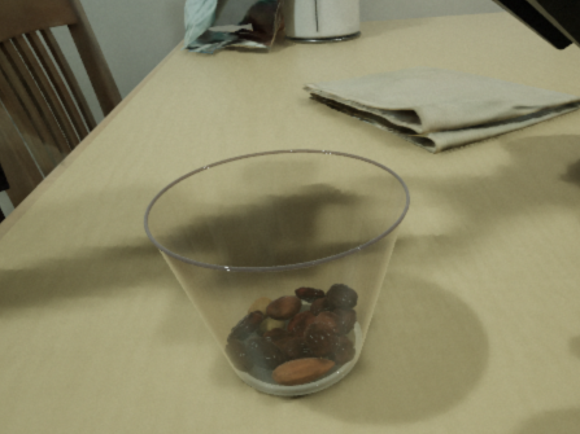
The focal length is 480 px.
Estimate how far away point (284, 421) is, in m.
0.17
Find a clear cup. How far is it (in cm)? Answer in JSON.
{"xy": [222, 231], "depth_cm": 19.8}
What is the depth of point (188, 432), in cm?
16.5
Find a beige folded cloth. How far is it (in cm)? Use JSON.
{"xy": [417, 106], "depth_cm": 38.0}
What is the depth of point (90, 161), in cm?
39.7
